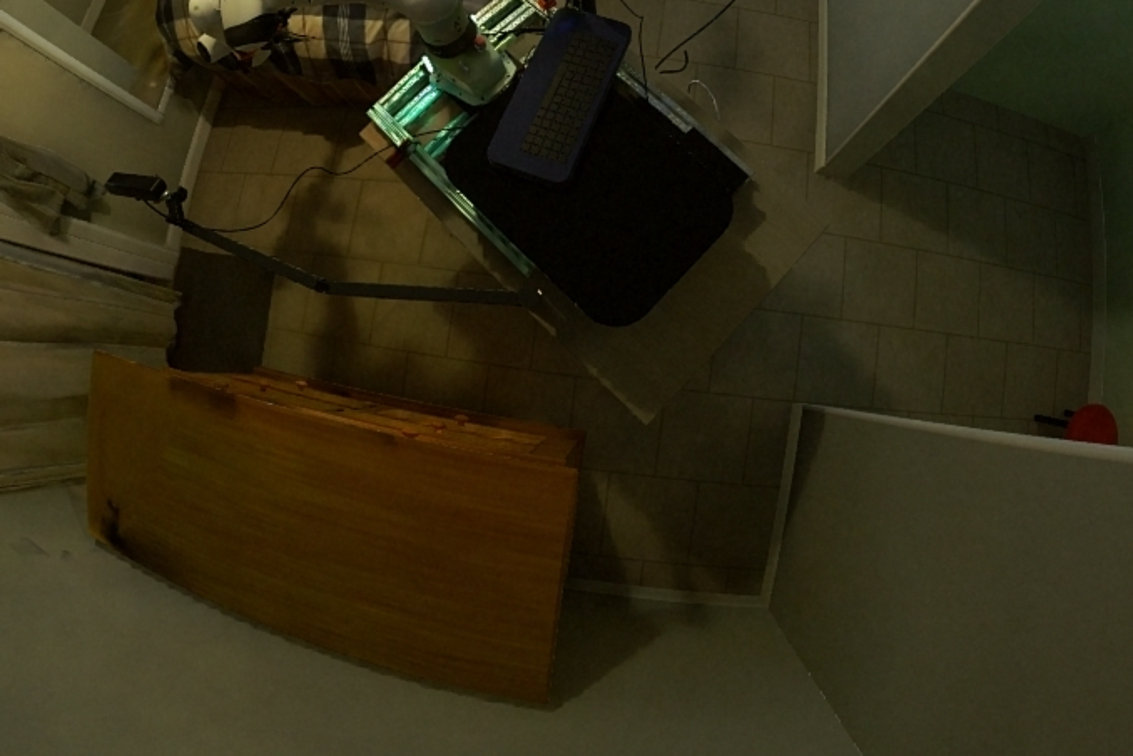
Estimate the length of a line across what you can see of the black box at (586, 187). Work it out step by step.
True span ≈ 35.7 cm
Endpoints: (523, 254), (651, 119)
Span in the image = √((651 - 523)² + (254 - 119)²) = 186 px
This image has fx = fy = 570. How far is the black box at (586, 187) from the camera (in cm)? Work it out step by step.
Distance = focal length × true span / span in the image = 570 × 35.7 / 186 = 109.4 cm
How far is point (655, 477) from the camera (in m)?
1.871
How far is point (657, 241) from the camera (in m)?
1.023
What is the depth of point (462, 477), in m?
1.017
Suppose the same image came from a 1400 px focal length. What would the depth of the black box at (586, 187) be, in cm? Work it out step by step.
Distance = focal length × true span / span in the image = 1400 × 35.7 / 186 = 268.7 cm
